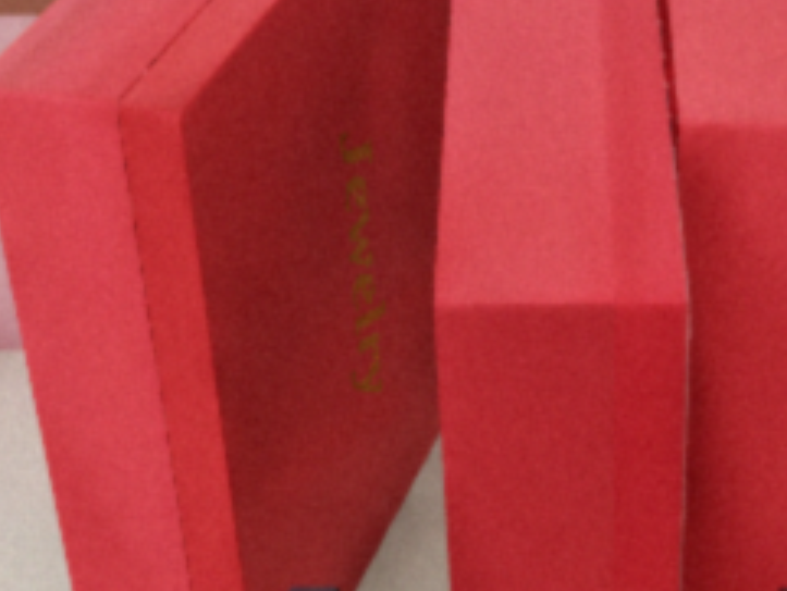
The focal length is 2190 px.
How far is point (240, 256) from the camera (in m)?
0.24
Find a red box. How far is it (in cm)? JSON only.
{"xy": [573, 79], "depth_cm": 21.9}
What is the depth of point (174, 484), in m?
0.25
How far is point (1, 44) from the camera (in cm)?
31.0
